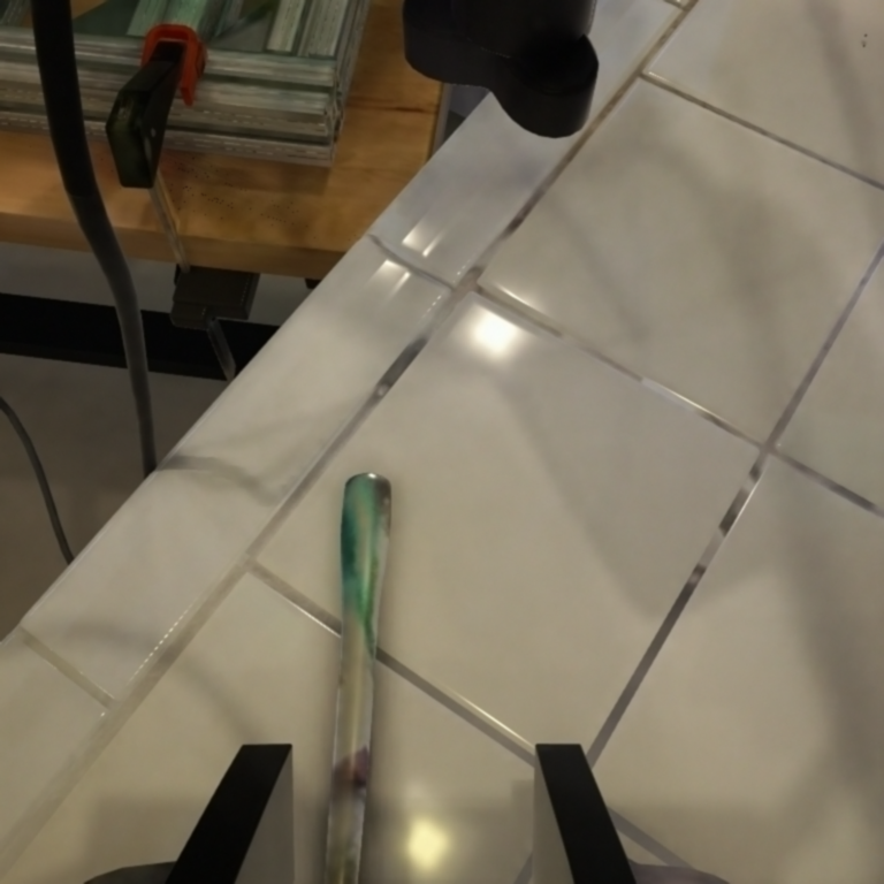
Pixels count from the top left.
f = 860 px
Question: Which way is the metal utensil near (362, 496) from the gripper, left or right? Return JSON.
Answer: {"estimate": "left"}

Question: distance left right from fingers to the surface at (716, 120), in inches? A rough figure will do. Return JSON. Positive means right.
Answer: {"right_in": 4}

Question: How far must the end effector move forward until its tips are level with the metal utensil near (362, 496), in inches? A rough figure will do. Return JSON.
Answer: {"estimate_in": 5}

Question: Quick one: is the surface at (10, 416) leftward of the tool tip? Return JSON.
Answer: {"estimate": true}

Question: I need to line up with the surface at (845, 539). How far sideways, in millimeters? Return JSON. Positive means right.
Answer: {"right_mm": 116}

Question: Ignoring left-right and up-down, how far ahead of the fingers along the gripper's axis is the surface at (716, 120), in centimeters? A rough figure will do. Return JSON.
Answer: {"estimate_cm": 20}

